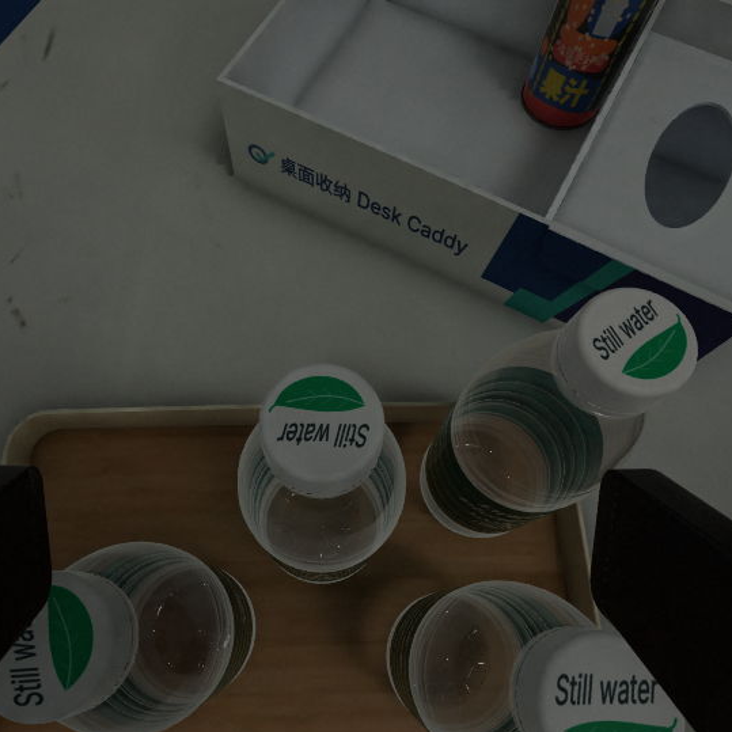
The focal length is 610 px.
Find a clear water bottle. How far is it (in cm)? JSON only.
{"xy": [500, 435], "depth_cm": 20.2}
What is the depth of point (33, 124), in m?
0.429
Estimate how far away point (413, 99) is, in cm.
43.1
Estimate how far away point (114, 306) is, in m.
0.379
